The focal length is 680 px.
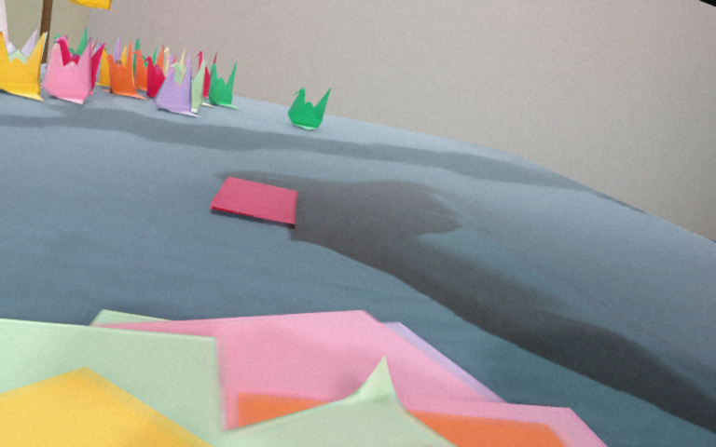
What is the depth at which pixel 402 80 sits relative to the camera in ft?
7.017

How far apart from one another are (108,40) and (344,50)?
2.302 feet

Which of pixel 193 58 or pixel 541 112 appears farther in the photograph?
pixel 541 112

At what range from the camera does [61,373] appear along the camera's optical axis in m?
0.132

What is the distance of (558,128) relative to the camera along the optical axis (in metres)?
2.242

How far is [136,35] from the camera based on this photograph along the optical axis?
2008 mm

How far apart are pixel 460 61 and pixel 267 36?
609 millimetres

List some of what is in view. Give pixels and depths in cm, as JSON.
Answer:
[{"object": "pink crane", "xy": [66, 78], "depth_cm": 52.2}, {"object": "yellow crane", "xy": [28, 80], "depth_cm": 50.6}, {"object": "orange crane", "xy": [120, 77], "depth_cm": 62.1}, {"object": "red folded paper", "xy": [244, 203], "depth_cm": 29.8}, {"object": "lilac crane", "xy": [170, 88], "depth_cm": 58.3}, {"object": "green crane", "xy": [305, 116], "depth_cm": 68.3}]

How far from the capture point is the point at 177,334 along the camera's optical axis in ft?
0.523

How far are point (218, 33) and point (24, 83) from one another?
161.0cm

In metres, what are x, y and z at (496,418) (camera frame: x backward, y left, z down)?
(-0.153, -0.031, 0.044)

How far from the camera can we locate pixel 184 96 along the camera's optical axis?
1.957ft

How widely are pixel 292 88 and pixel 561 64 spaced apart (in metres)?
0.872

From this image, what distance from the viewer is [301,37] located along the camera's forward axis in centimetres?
206.8

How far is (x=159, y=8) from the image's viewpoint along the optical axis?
1998 mm

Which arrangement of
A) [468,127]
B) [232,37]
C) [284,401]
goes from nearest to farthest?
[284,401]
[232,37]
[468,127]

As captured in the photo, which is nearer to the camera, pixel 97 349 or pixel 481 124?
pixel 97 349

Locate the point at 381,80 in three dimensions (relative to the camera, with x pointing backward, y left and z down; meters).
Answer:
(-2.131, -0.075, -0.450)
